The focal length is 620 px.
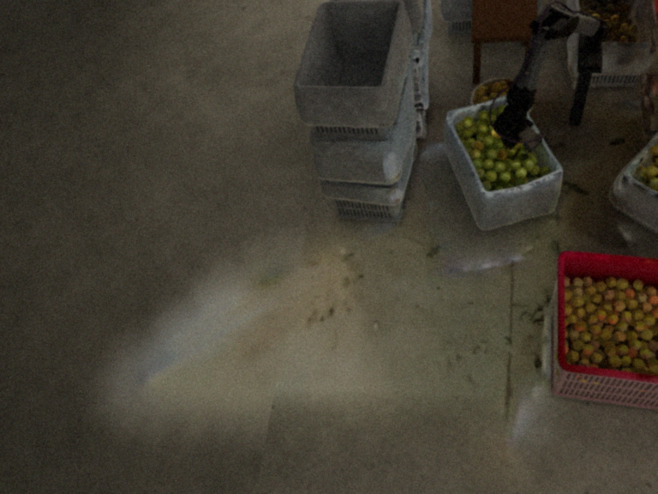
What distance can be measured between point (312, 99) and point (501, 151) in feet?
2.477

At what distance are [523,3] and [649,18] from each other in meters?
0.488

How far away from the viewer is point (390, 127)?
6.669ft

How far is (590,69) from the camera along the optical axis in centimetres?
216.2

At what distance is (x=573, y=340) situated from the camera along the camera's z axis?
1884 mm

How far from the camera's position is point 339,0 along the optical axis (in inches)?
82.17

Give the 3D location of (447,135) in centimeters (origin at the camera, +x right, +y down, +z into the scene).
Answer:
(45.8, -42.8, 239.2)

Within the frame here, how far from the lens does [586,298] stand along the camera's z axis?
6.227 feet

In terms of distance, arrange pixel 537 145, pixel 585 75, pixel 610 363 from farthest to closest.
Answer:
1. pixel 585 75
2. pixel 537 145
3. pixel 610 363

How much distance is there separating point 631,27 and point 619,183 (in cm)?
82.0

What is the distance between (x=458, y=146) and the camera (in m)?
2.275

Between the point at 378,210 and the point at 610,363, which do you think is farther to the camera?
the point at 378,210

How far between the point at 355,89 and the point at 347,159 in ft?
1.039

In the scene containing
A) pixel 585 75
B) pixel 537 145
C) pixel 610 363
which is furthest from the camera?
pixel 585 75

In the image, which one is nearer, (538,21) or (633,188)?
(538,21)

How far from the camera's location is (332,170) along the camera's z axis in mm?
2175

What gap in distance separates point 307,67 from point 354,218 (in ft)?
2.276

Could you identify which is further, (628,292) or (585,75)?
(585,75)

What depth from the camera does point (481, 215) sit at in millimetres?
2234

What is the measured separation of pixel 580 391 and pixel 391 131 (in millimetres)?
1006

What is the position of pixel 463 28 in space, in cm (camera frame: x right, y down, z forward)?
(63.0, -101.7, 288.9)

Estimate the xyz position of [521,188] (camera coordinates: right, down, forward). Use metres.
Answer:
(0.658, -0.201, 2.119)

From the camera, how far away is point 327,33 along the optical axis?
213.0 cm
